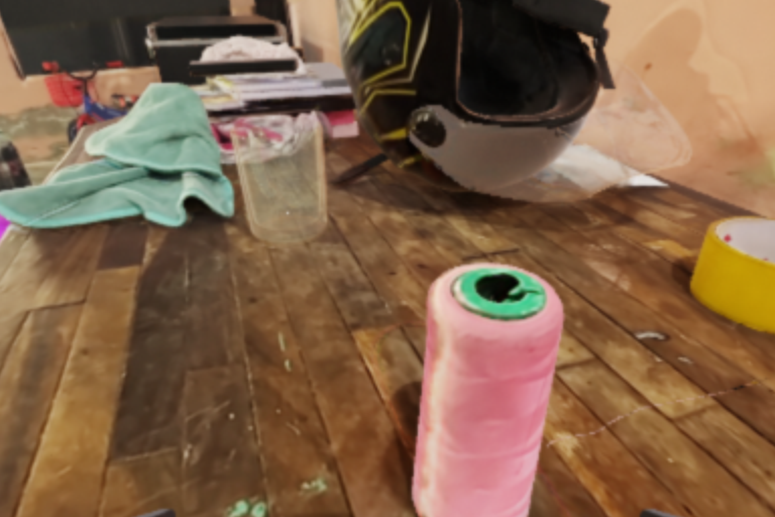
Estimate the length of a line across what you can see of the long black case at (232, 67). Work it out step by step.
Actual size ≈ 15.5 cm
Endpoints: (190, 69), (298, 64)
Apparent size = √((298 − 190)² + (69 − 64)²) = 108 px
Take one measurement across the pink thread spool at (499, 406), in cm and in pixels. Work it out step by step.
Actual size ≈ 4.4 cm
Endpoints: (421, 400), (546, 410)
Apparent size = √((546 − 421)² + (410 − 400)²) = 125 px
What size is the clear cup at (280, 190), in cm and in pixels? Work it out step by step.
Actual size ≈ 12.4 cm
Endpoints: (275, 117), (284, 244)
Apparent size = √((284 − 275)² + (244 − 117)²) = 127 px
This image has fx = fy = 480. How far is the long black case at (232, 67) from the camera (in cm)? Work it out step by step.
Depth = focal length × actual size ÷ apparent size = 480 × 15.5 ÷ 108 = 68.9 cm
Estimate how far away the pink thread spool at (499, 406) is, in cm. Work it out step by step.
Depth = focal length × actual size ÷ apparent size = 480 × 4.4 ÷ 125 = 16.9 cm
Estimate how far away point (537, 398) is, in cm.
16.2
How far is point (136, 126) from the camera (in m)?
0.585
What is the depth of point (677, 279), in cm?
38.7
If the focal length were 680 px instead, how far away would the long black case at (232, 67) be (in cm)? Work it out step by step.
Depth = focal length × actual size ÷ apparent size = 680 × 15.5 ÷ 108 = 97.6 cm
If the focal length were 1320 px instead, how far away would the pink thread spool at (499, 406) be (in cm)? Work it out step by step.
Depth = focal length × actual size ÷ apparent size = 1320 × 4.4 ÷ 125 = 46.5 cm
